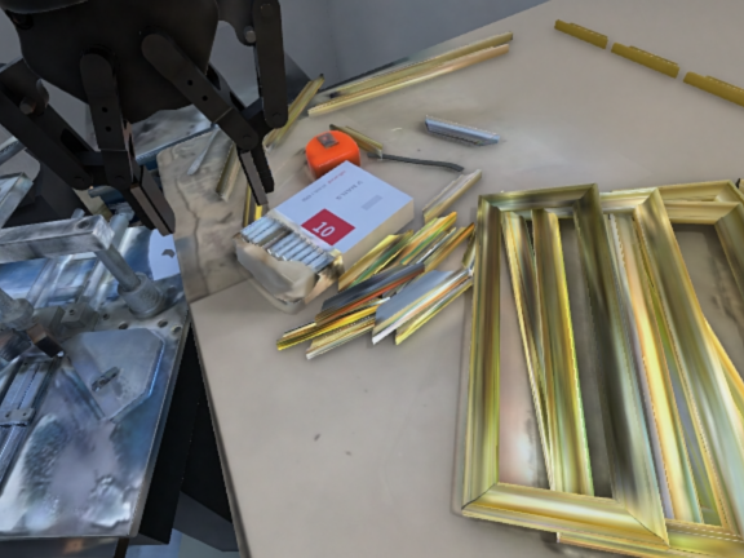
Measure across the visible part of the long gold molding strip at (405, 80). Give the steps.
True size ≈ 35.4 cm
Edge pixels: (308, 113), (508, 46)
Apparent size = √((508 - 308)² + (113 - 46)²) = 211 px
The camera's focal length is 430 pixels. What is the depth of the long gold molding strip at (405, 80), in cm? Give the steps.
Depth = focal length · true size / apparent size = 430 · 35.4 / 211 = 72.1 cm
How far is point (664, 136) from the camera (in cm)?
53.3
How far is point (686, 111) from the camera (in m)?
0.555
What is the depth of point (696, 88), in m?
0.581
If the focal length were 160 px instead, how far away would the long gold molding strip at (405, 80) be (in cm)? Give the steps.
Depth = focal length · true size / apparent size = 160 · 35.4 / 211 = 26.8 cm
